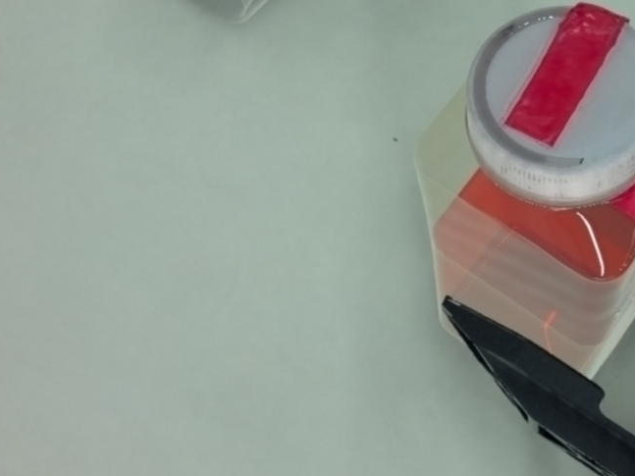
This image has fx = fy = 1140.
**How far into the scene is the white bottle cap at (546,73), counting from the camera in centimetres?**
22.3 centimetres

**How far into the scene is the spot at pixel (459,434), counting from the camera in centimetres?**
36.7 centimetres

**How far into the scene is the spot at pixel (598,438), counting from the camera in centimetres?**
29.9 centimetres

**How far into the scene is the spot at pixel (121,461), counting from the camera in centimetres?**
37.9 centimetres

